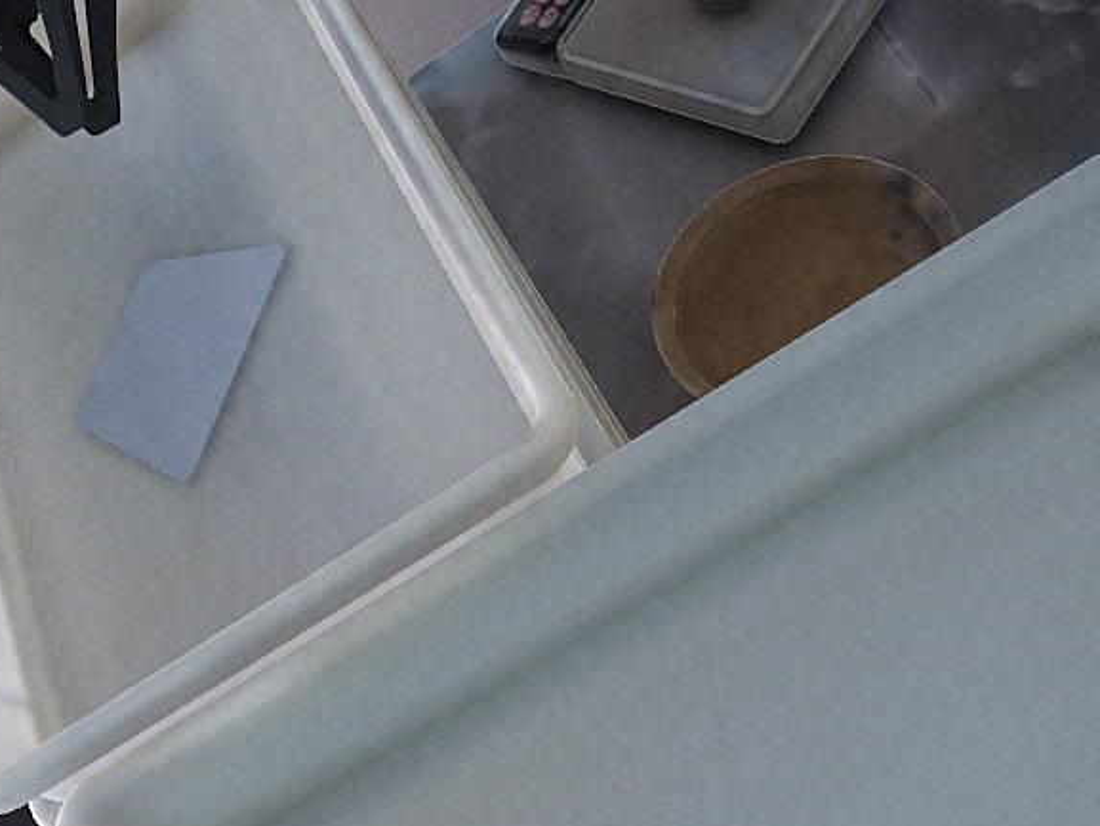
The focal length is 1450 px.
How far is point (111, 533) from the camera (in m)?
0.70
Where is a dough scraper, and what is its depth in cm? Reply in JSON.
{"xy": [138, 403], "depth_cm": 72.6}
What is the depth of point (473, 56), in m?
0.97
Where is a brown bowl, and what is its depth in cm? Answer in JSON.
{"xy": [675, 365], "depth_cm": 73.3}
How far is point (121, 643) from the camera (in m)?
0.67
